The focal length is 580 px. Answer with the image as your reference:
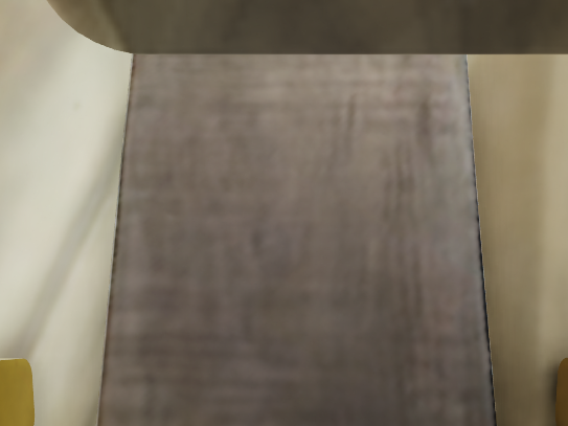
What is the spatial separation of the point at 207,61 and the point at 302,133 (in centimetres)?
2.6

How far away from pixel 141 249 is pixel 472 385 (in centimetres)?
6.4

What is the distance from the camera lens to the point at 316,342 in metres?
0.104

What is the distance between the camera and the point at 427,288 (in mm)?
105

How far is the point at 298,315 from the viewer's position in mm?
105

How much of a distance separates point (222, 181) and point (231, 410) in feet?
0.137

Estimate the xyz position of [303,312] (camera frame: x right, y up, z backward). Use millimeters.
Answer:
(4, -18, -105)

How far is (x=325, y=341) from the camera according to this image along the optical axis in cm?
10.4

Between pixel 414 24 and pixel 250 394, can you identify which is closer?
pixel 414 24

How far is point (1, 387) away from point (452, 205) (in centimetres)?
8.4

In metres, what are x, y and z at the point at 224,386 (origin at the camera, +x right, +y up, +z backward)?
(-0.010, -0.030, -0.103)

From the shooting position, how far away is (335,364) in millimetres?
103

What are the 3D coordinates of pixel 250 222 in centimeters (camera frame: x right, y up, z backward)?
(-0.6, -0.2, -11.0)

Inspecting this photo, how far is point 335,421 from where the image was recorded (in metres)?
0.100

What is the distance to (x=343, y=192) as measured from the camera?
0.111 metres

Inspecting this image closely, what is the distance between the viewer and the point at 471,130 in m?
0.113

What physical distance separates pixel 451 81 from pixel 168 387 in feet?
0.261

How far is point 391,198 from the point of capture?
0.110 meters

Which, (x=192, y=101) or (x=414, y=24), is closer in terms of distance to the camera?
(x=414, y=24)

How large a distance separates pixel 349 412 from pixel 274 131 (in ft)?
0.177

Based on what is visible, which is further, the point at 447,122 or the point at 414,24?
the point at 447,122
